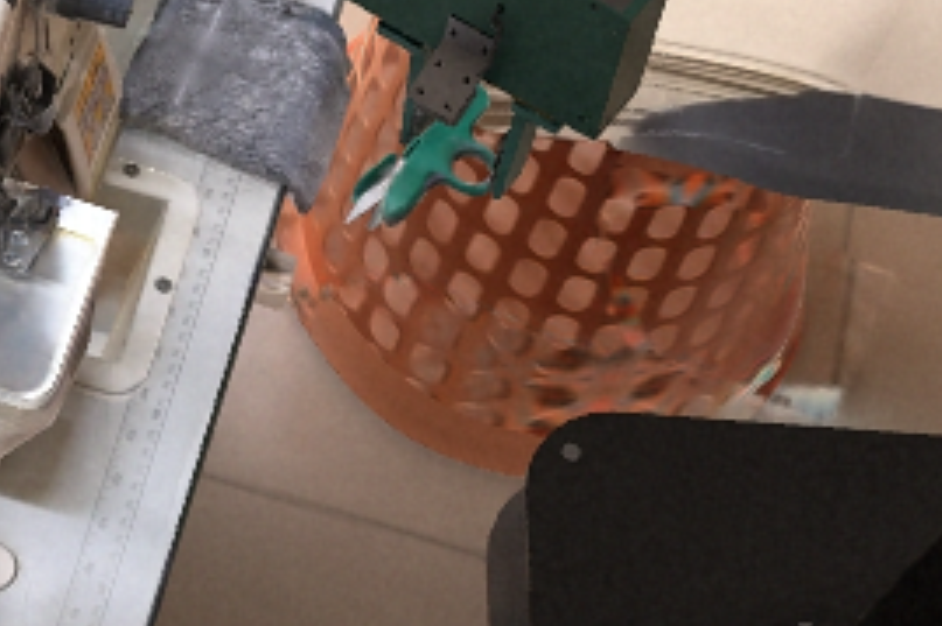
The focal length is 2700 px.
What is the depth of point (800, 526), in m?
1.793
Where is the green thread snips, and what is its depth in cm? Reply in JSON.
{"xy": [421, 162], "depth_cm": 139.2}
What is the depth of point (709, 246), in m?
1.984
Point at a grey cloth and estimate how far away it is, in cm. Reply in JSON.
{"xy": [257, 96], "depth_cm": 147.6}
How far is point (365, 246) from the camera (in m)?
2.133
